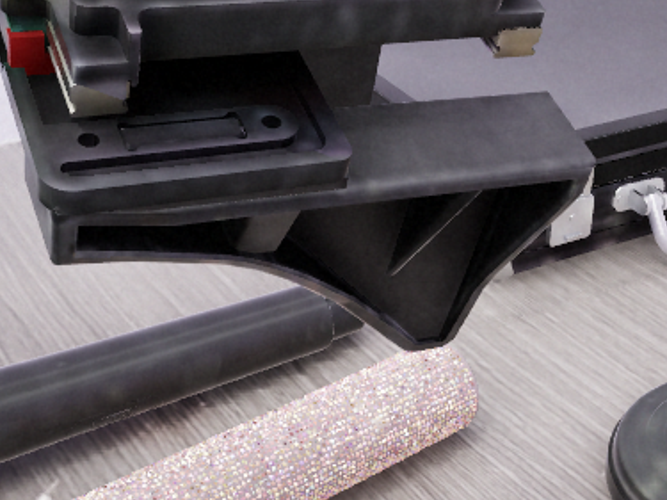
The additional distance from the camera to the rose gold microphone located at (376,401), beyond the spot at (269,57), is 0.24 meters.
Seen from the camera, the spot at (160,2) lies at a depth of 0.19 meters.
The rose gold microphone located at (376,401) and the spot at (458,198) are 0.24 meters apart.
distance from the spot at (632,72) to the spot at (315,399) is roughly 0.31 meters
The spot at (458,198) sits 0.23 meters from the camera.
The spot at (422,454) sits 0.49 meters from the camera.
